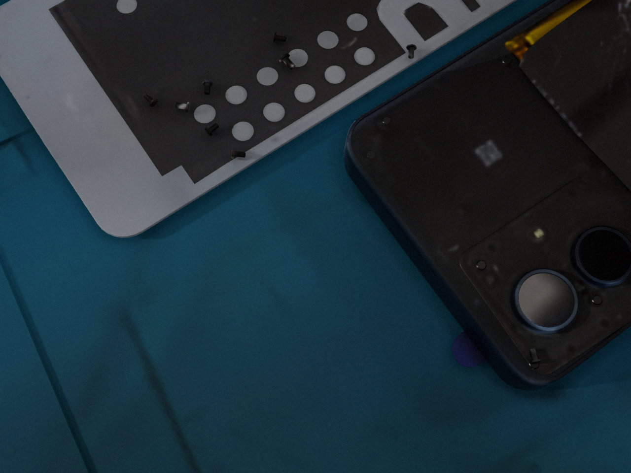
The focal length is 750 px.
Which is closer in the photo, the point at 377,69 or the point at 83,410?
the point at 83,410

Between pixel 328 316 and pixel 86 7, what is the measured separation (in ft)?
0.327

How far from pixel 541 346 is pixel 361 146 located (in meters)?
0.060

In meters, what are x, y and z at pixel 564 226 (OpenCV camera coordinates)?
(0.056, -0.002, 0.170)

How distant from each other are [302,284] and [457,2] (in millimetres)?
85

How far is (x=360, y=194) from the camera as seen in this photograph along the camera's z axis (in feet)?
0.599

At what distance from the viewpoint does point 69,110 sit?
0.182 metres

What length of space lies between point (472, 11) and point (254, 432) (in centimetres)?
11.9

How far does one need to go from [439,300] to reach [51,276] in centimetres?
9.1

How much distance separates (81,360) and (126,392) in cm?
1.3

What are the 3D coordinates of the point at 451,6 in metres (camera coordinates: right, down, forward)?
(0.035, -0.060, 0.195)

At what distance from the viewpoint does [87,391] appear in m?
0.166

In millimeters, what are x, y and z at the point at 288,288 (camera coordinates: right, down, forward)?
(-6, 12, 175)

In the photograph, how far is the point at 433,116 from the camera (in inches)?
7.00

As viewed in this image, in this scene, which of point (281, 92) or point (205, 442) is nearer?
point (205, 442)

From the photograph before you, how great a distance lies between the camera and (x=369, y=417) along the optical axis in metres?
0.166

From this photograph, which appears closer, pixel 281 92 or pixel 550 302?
pixel 550 302

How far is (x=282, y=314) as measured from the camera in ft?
0.566

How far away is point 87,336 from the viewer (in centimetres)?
17.0

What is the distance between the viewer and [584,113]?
0.581 feet

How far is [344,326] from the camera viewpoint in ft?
0.565
